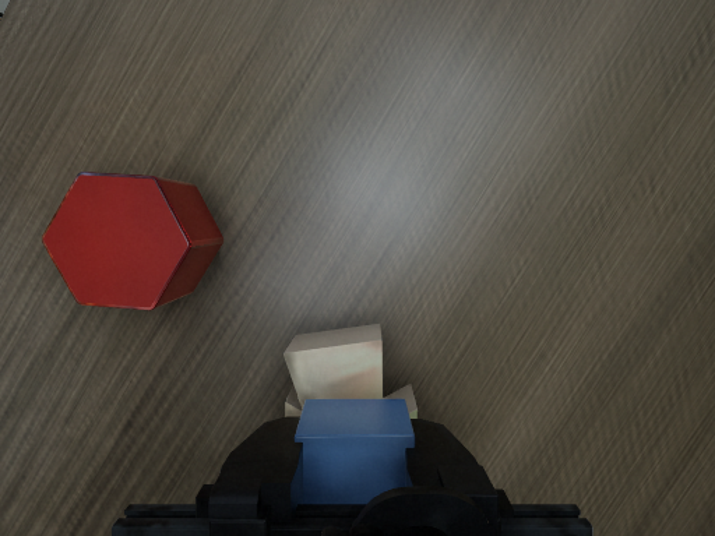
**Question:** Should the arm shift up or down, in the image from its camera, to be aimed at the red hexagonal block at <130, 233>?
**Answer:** up

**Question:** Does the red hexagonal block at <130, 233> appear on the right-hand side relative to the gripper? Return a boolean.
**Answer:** false

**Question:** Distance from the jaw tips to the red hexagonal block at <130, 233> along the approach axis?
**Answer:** 0.6 cm

